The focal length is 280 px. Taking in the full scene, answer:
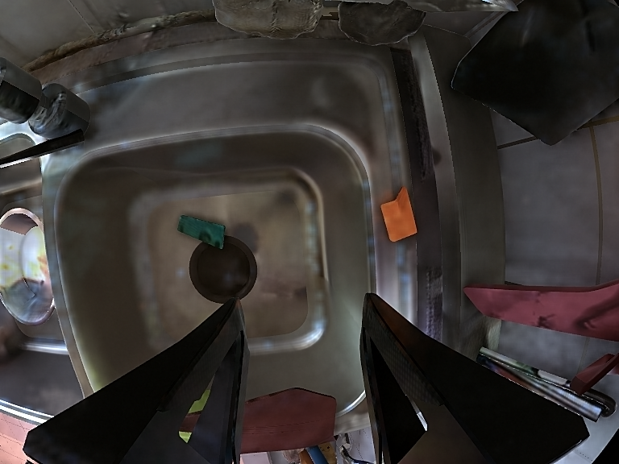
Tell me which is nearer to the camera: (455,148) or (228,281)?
(455,148)

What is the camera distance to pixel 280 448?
0.766ft

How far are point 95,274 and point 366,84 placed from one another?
0.361m

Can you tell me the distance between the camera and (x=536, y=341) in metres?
0.201

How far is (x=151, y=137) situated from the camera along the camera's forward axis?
8.29 inches

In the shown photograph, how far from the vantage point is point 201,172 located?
33.9 centimetres

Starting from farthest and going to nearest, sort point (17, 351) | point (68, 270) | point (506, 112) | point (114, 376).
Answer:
point (17, 351) → point (114, 376) → point (68, 270) → point (506, 112)

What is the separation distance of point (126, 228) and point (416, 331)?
0.398 meters

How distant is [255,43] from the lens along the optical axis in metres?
0.217

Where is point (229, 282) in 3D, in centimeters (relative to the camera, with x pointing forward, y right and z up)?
(40.8, -12.2, -7.6)

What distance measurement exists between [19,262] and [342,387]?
59.9 cm

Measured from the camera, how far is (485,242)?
9.44 inches

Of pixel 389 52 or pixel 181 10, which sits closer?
pixel 181 10

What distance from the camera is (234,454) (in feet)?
0.213

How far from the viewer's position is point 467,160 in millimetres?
231

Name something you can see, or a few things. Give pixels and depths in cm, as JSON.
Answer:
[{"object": "dark tap lever", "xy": [56, 142], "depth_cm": 16.2}, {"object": "orange scraper", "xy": [393, 217], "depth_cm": 24.5}, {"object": "green rectangular block", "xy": [212, 236], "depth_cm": 37.1}, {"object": "long red utensil", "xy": [580, 303], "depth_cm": 12.5}, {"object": "metal tap", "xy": [21, 105], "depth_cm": 10.8}]

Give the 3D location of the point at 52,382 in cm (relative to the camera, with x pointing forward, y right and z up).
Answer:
(25.7, -39.9, -23.4)
